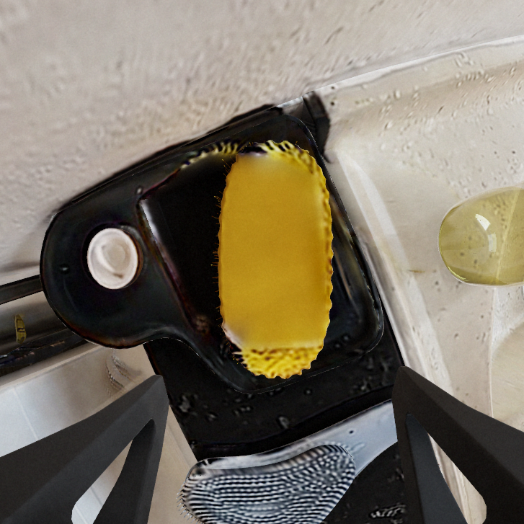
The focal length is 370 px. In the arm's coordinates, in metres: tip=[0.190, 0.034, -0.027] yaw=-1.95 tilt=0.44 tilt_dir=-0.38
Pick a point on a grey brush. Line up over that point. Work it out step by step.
Grey brush: pixel (313, 463)
Going straight down, the gripper lands at: (280, 344)
Gap right in the image ≈ 0.019 m
Gap up in the image ≈ -0.077 m
Image right, in the arm's axes = (cos(yaw), sin(yaw)) = (cos(-1.95), sin(-1.95)) = (-0.370, -0.929)
Image up, in the arm's axes = (-sin(yaw), cos(yaw)) = (0.929, -0.370)
Move = gap right × image right + gap up × image up = 0.019 × (-0.370, -0.929) + (-0.077) × (0.929, -0.370) = (-0.079, 0.011) m
Goal = tip + move = (0.190, 0.034) + (-0.079, 0.011) = (0.111, 0.045) m
Distance to move = √((-0.079)² + 0.011²) = 0.080 m
Lined up before moving (within 0.02 m)? 0.080 ≥ 0.02, so no
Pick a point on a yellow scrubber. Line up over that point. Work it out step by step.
Yellow scrubber: pixel (258, 292)
Going straight down, the gripper lands at: (280, 344)
Gap right in the image ≈ -0.011 m
Gap up in the image ≈ 0.027 m
Image right, in the arm's axes = (cos(yaw), sin(yaw)) = (cos(-1.95), sin(-1.95)) = (-0.370, -0.929)
Image up, in the arm's axes = (-sin(yaw), cos(yaw)) = (0.929, -0.370)
Move = gap right × image right + gap up × image up = -0.011 × (-0.370, -0.929) + 0.027 × (0.929, -0.370) = (0.029, 0.000) m
Goal = tip + move = (0.190, 0.034) + (0.029, 0.000) = (0.219, 0.034) m
Distance to move = √(0.029² + 0.000²) = 0.029 m
Lined up before moving (within 0.02 m)? 0.029 ≥ 0.02, so no
